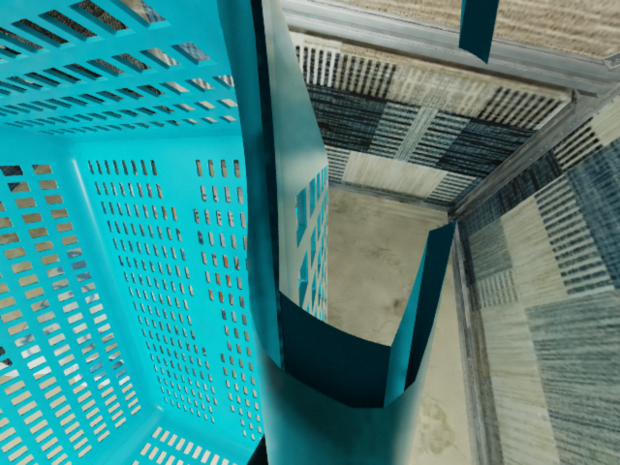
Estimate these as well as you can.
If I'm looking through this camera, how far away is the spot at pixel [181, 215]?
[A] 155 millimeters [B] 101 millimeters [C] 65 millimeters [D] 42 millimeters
[A]
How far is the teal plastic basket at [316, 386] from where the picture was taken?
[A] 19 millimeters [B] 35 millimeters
[A]
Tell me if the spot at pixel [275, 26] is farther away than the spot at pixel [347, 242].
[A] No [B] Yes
[A]
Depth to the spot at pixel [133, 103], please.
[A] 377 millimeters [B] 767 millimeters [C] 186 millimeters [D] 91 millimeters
[D]
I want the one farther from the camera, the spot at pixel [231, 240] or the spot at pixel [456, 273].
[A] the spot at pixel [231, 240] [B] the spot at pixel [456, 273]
[B]
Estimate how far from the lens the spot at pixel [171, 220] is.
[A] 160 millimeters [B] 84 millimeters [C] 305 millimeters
[A]
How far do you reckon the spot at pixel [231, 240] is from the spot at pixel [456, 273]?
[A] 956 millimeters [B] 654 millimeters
[B]
